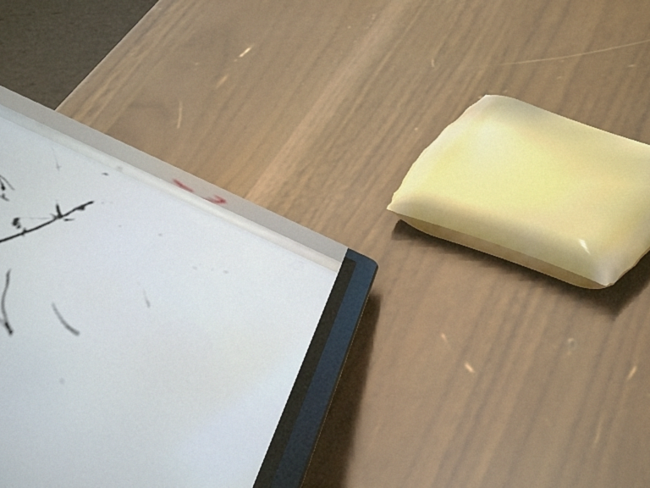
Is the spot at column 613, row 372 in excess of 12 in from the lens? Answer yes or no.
Yes
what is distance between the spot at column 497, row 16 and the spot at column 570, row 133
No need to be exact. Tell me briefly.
Somewhere around 5 in.
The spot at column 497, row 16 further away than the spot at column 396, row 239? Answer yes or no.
Yes
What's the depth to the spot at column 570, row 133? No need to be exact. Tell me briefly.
It's about 25 in away.
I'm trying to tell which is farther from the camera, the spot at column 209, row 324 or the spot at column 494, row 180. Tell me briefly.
The spot at column 494, row 180.
